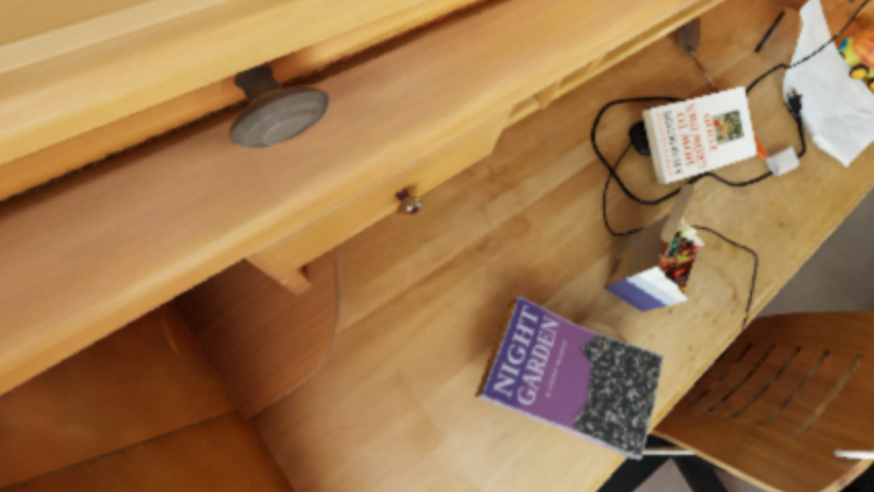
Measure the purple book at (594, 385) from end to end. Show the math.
Real size ≈ 17.4 cm
Edges: (493, 345), (652, 408)
Apparent size = √((652 − 493)² + (408 − 345)²) = 171 px
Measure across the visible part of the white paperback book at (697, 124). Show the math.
Real size ≈ 10.3 cm
Edges: (692, 99), (708, 169)
Apparent size = √((708 − 692)² + (169 − 99)²) = 72 px
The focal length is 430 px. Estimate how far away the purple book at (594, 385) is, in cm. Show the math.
Depth = focal length × real size / apparent size = 430 × 17.4 / 171 = 43.8 cm
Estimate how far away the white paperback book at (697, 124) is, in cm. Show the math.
Depth = focal length × real size / apparent size = 430 × 10.3 / 72 = 61.5 cm
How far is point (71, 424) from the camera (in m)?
0.210
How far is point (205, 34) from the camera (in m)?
0.099
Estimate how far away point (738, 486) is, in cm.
123.8
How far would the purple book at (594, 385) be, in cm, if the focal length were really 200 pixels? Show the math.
Depth = focal length × real size / apparent size = 200 × 17.4 / 171 = 20.4 cm
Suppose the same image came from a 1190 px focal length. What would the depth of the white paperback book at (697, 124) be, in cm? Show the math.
Depth = focal length × real size / apparent size = 1190 × 10.3 / 72 = 170.2 cm
